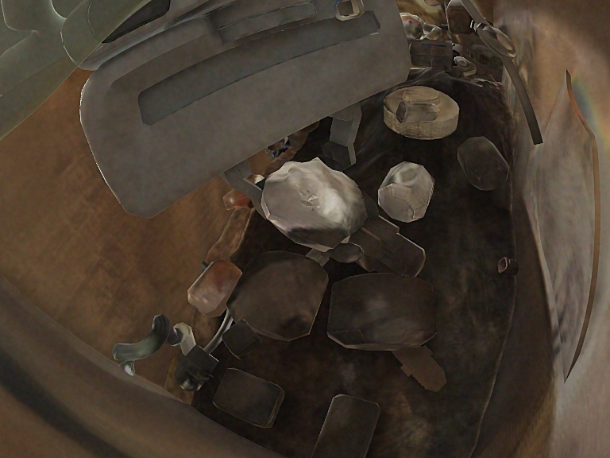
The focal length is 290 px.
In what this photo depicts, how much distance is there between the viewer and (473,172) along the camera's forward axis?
159 mm

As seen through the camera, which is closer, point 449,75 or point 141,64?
point 141,64

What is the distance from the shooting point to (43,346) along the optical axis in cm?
6.4

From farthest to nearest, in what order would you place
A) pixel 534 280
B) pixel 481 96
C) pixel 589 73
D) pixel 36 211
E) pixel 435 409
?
1. pixel 481 96
2. pixel 435 409
3. pixel 534 280
4. pixel 36 211
5. pixel 589 73

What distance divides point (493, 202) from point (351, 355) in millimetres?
162

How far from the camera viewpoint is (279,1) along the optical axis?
0.307 ft

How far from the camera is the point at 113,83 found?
80 millimetres

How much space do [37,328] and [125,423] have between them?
0.060 meters

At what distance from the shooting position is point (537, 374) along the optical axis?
0.313 feet

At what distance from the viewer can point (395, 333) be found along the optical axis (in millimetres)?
124

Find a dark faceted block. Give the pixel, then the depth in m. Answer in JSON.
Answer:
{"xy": [359, 302], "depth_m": 0.138}

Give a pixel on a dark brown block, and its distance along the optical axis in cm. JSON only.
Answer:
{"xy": [237, 395], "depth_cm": 15.1}

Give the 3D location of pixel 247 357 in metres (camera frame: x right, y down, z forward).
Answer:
(-0.046, 0.102, 0.209)

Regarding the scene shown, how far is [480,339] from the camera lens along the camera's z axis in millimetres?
154

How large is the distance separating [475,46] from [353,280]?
29.2 centimetres

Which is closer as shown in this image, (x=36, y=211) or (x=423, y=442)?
(x=36, y=211)

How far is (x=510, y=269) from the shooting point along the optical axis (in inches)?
6.13

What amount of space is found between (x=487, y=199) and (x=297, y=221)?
0.537 ft

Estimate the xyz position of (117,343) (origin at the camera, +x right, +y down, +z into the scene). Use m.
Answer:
(-0.133, 0.081, 0.161)
